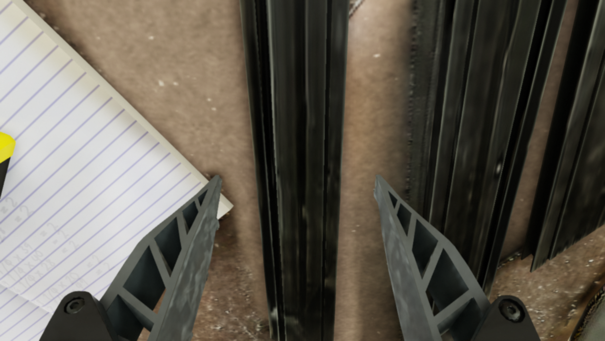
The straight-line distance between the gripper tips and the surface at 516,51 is 0.11 meters.
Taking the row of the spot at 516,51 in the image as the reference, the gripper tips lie below it.
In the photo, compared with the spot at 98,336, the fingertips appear higher.
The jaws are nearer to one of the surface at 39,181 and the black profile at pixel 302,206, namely the black profile at pixel 302,206.
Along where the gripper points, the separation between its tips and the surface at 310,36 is 0.04 meters.
